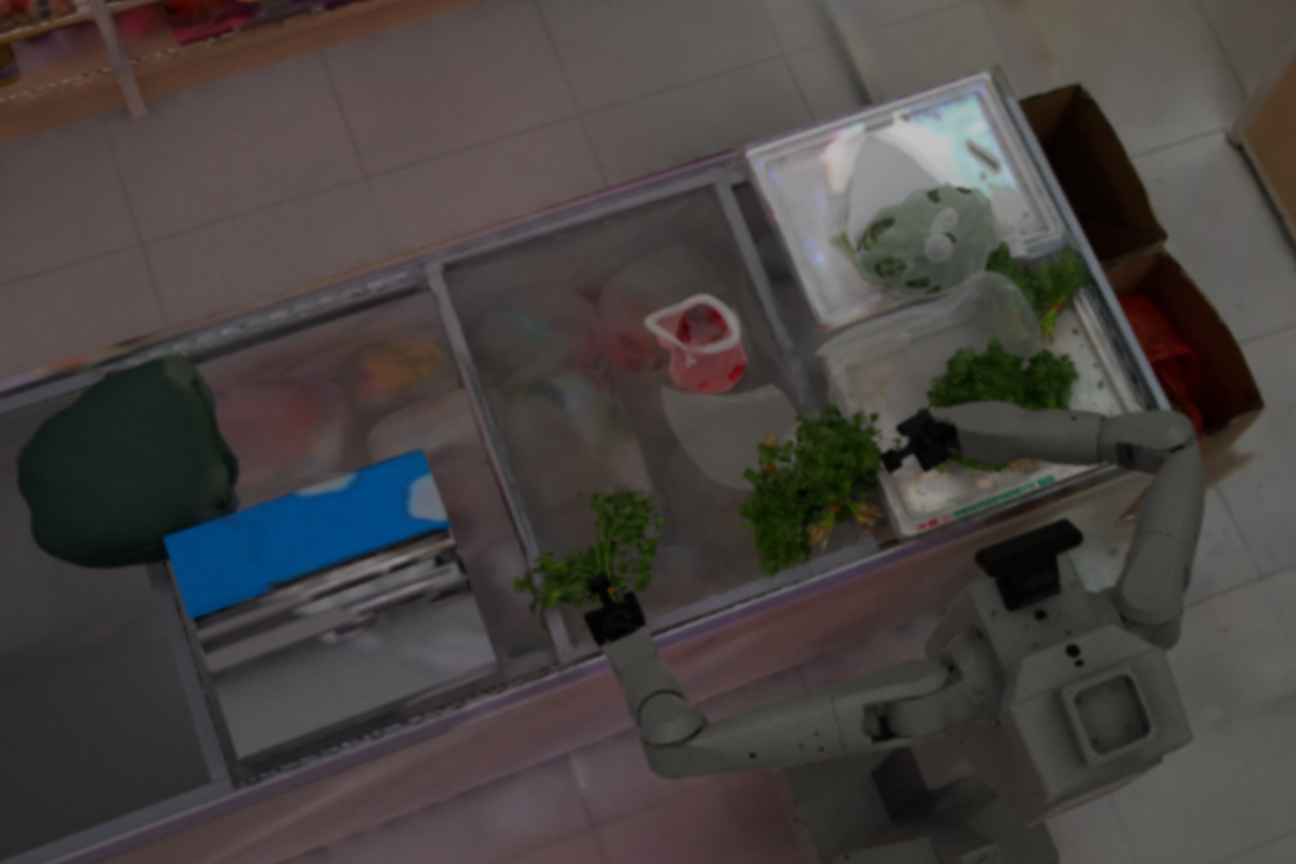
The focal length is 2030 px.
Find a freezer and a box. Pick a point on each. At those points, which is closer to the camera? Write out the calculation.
Freezer: pixel (532, 295), depth ≈ 435.3 cm
Box: pixel (301, 664), depth ≈ 392.6 cm
Compare the depths: 392.6 < 435.3
Answer: box
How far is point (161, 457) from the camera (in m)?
3.93
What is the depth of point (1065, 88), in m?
4.88
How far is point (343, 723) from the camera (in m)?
3.93
